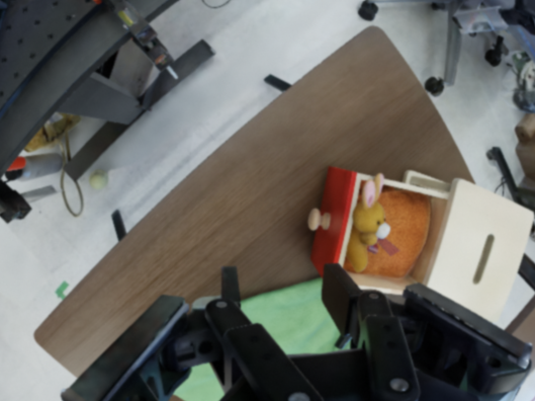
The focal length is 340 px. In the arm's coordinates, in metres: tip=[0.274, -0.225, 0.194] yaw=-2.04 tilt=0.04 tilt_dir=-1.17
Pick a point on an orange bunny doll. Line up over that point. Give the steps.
Orange bunny doll: at (374, 228)
Going straight down, the gripper lands at: (240, 204)
Gap right in the picture ≈ 0.114 m
Gap up in the picture ≈ -0.005 m
Picture right, in the arm's axes = (cos(yaw), sin(yaw)) = (cos(-2.04), sin(-2.04)) = (-0.452, -0.892)
Picture up, in the arm's axes = (-sin(yaw), cos(yaw)) = (0.892, -0.452)
Move = gap right * picture right + gap up * picture up = 0.114 * (-0.452, -0.892) + (-0.005) * (0.892, -0.452) = (-0.056, -0.099) m
New position = tip + move = (0.274, -0.225) + (-0.056, -0.099) = (0.218, -0.324) m
Distance to move = sqrt((-0.056)^2 + (-0.099)^2) = 0.114 m
Lined up already (within 0.02 m)? 0.114 >= 0.02, so no
